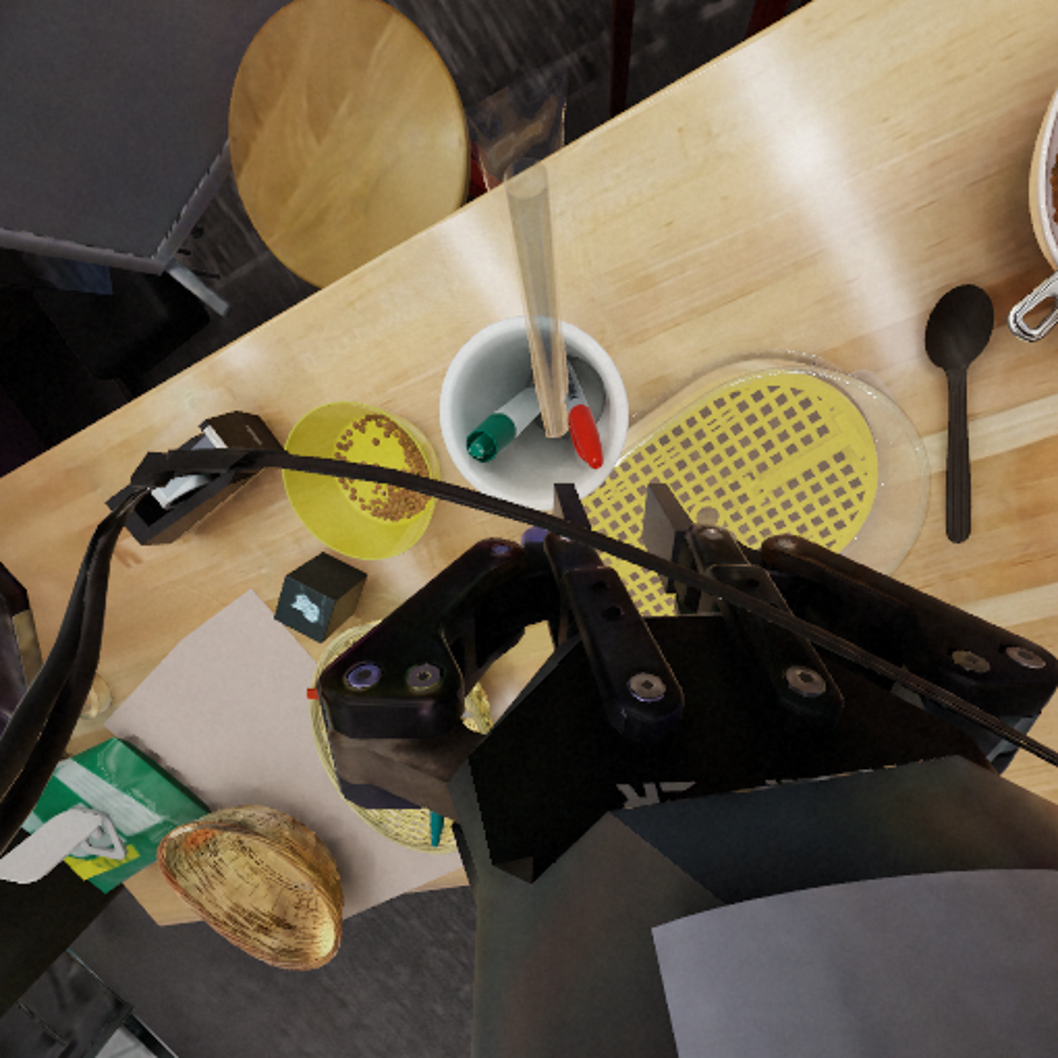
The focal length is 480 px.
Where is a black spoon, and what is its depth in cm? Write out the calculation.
Location: (959, 318)
Opposite edges: (959, 286), (959, 543)
Apparent size = 543 - 286 = 257 px
Real size ≈ 16.7 cm
Distance = focal length * real size / apparent size = 480 * 16.7 / 257 = 31.2 cm
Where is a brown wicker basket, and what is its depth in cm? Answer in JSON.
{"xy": [266, 911], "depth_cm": 58.9}
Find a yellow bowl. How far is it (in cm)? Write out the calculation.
Location: (312, 490)
Opposite edges: (290, 505), (425, 532)
Apparent size = sqrt((425 - 290)^2 + (532 - 505)^2) = 138 px
Real size ≈ 10.6 cm
Distance = focal length * real size / apparent size = 480 * 10.6 / 138 = 36.9 cm
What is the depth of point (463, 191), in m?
0.610
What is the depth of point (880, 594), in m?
0.105
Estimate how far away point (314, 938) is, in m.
0.566
